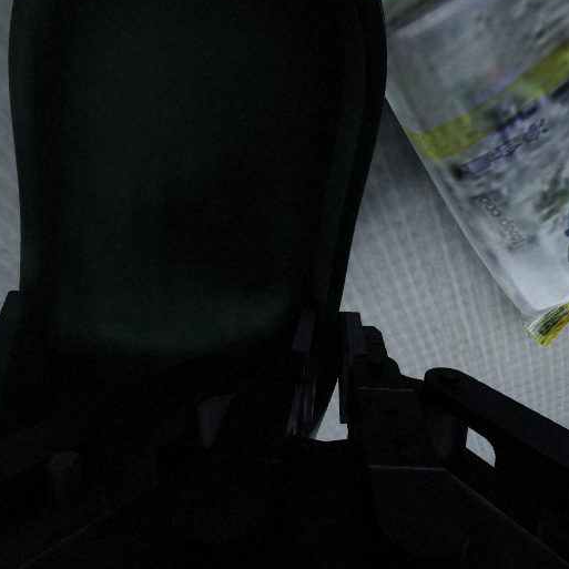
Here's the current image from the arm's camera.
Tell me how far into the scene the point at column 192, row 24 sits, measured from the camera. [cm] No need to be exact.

Somewhere near 10 cm.

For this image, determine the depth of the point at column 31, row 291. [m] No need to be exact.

0.14 m from the camera.

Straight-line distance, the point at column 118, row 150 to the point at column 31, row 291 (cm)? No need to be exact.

Close to 5 cm.

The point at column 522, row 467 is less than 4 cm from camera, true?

No.

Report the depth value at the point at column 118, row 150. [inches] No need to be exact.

Maybe 5 in.

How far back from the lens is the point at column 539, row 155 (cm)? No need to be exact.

Estimated at 15 cm.

